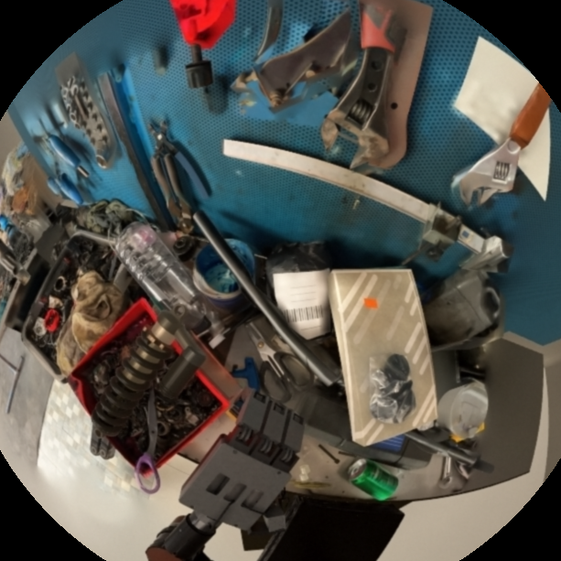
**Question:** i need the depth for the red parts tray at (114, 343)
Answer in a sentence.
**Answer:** The camera sees the red parts tray at (114, 343) at a depth of 12.0 inches.

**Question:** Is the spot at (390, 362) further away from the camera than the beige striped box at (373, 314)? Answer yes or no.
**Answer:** no

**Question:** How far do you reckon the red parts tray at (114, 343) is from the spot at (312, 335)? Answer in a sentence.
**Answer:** Taking depth into account, the red parts tray at (114, 343) and the spot at (312, 335) are 13.4 inches apart.

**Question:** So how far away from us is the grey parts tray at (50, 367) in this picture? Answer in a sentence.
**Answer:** Seen from the camera, the grey parts tray at (50, 367) lies at a depth of 12.2 inches.

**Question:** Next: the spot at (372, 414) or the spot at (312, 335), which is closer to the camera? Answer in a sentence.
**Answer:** Of the spot at (372, 414) and the spot at (312, 335), the camera is closer to the spot at (372, 414).

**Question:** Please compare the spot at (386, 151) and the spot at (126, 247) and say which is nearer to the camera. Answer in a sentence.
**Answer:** Measured from the camera, the closer of the spot at (386, 151) and the spot at (126, 247) is the spot at (386, 151).

